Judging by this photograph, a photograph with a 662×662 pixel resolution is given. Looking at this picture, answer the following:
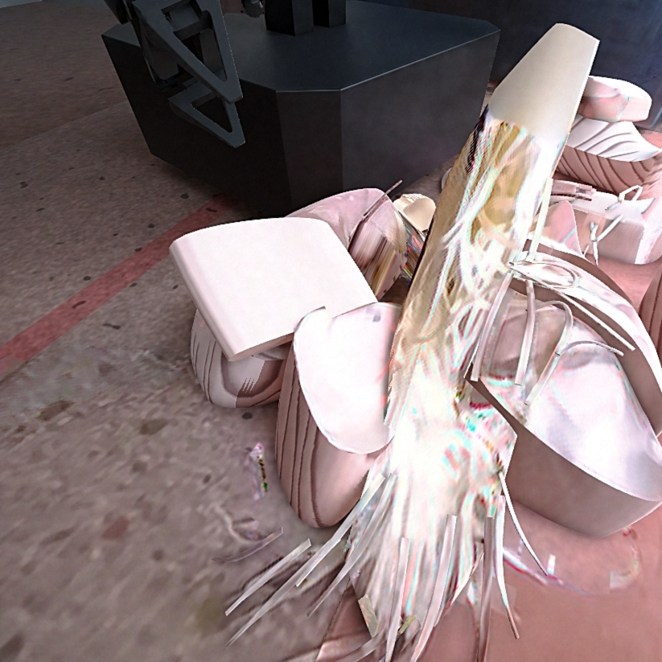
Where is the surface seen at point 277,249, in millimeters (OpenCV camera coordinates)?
(-59, -91, 419)

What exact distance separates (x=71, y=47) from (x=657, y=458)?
95.75 inches

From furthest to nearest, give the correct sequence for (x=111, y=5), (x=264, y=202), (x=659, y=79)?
(x=659, y=79) → (x=264, y=202) → (x=111, y=5)

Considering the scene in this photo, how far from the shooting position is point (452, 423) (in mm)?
314

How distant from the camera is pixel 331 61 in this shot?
0.597 meters

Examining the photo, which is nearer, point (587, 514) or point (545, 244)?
point (587, 514)

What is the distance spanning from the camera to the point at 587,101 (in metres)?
0.749

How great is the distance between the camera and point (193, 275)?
38.9 cm

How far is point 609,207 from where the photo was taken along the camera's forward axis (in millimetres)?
588

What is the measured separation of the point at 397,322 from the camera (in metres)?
0.397

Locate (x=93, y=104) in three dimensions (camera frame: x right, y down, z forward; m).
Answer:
(-0.750, -0.716, 1.252)

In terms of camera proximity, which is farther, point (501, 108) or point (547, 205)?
point (501, 108)

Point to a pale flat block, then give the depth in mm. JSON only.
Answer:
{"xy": [225, 273], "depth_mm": 390}

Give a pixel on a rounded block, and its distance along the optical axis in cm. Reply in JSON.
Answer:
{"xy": [314, 462], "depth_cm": 32.5}

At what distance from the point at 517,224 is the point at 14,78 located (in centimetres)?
189.2

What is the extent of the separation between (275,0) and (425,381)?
76.5 cm

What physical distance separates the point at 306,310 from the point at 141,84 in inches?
25.72

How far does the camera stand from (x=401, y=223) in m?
0.540

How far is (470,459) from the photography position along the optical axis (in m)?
0.301
